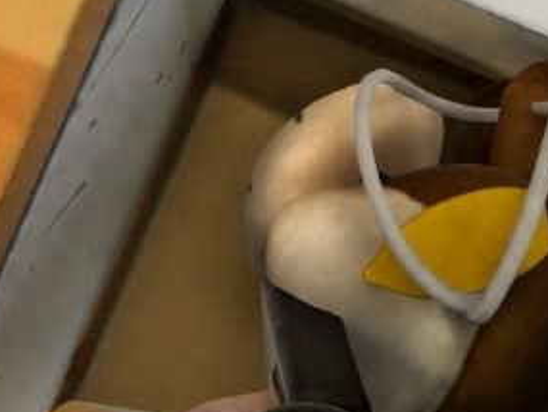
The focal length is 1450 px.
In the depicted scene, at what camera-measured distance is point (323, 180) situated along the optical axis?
0.166 m

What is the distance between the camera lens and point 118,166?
19.6cm

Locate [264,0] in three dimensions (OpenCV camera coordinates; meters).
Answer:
(-0.001, -0.031, 0.220)

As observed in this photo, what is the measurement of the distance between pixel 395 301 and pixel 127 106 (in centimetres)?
5.0

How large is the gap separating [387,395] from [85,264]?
0.214ft

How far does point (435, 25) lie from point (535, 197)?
5.5cm

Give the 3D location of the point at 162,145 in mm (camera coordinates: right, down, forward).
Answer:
(-17, -9, 225)

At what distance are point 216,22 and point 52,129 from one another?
0.233 ft

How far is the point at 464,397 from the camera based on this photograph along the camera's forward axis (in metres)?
0.150

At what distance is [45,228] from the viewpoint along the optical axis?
0.168 m

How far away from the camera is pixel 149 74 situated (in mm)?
188

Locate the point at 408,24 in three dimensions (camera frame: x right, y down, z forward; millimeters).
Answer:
(19, -26, 205)

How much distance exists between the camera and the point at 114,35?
6.25 inches

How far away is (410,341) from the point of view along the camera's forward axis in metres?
0.151

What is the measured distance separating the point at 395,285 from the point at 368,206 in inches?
0.51

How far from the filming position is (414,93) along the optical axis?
171 millimetres

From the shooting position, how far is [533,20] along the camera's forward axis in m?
0.153
